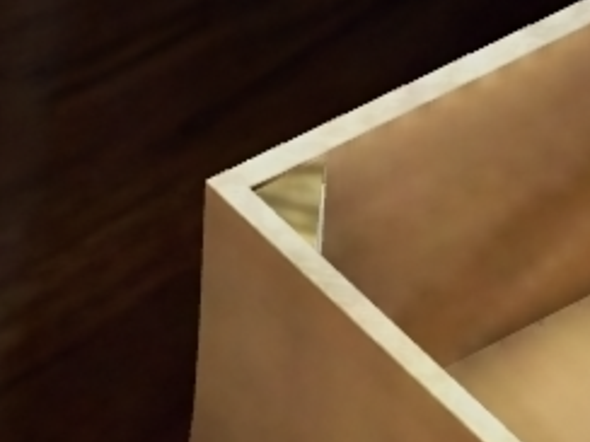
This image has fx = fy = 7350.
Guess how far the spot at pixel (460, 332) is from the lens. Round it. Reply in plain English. About 108 cm from the camera.
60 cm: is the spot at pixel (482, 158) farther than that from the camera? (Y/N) Y
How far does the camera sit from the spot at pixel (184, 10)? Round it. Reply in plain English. Close to 114 cm.
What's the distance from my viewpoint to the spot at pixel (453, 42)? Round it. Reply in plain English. Estimated at 114 cm.
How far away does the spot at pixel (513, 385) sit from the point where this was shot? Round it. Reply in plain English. 108 cm, roughly.
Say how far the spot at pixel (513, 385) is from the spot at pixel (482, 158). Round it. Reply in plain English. approx 4 cm
